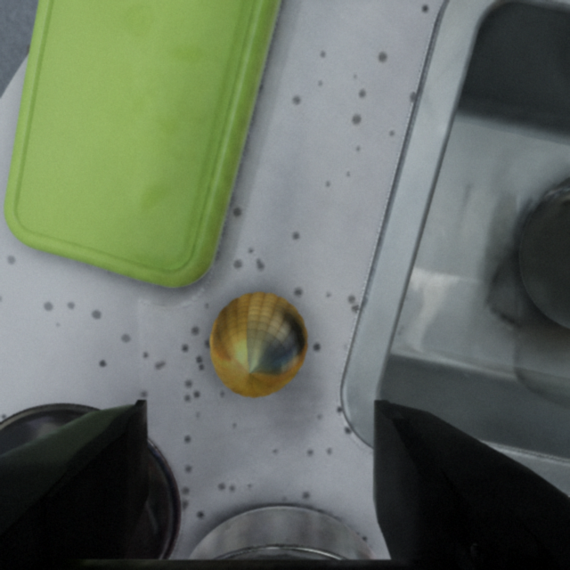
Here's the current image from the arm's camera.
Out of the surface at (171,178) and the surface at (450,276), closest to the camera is the surface at (171,178).
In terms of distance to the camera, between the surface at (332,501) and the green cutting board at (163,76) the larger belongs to the surface at (332,501).
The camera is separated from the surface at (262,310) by 4.8 in.
